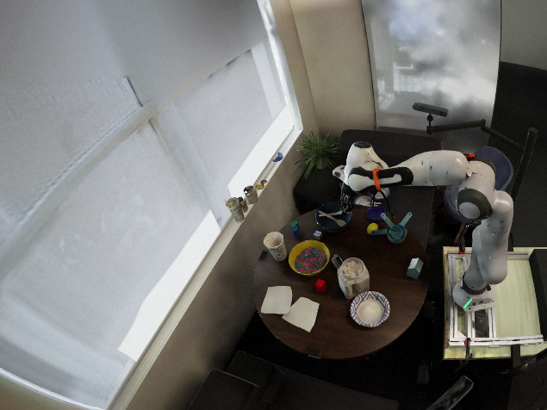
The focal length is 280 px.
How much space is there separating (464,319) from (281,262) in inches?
36.34

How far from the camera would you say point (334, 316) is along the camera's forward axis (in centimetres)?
100.3

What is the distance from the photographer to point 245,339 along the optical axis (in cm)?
203.3

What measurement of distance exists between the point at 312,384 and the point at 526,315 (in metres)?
1.245

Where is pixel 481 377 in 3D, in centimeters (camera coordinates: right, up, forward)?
(146.0, -121.5, 131.8)

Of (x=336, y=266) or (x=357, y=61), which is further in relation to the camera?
(x=357, y=61)

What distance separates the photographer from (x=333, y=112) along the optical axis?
2571 millimetres

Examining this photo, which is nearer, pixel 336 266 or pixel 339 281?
pixel 339 281

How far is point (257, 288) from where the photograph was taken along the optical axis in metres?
1.190

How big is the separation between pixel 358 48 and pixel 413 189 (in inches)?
50.40

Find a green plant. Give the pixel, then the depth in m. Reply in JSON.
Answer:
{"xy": [320, 148], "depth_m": 2.203}

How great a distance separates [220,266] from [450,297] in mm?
1288

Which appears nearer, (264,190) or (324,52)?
(264,190)

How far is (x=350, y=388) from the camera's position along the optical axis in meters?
1.612

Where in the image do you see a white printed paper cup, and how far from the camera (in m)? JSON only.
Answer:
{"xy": [277, 251], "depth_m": 1.201}

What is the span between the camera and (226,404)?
111.3 cm

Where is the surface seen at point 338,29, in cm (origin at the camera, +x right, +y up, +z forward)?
(53.6, 143.5, 194.2)

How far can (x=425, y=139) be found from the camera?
2101 mm

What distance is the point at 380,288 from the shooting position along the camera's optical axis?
1.026m
